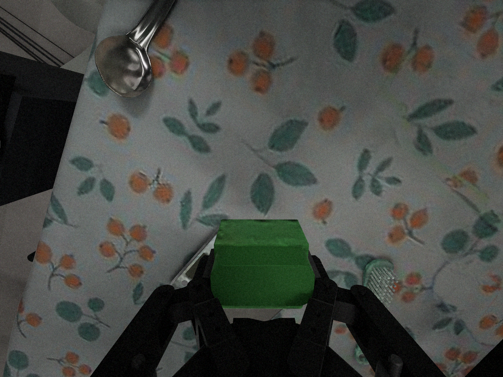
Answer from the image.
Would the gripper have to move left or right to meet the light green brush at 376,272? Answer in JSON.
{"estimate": "right"}
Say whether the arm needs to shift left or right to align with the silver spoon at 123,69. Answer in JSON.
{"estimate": "left"}
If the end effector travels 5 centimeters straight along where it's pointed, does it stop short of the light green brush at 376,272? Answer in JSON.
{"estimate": true}
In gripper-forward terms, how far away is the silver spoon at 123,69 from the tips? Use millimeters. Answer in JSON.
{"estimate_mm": 69}
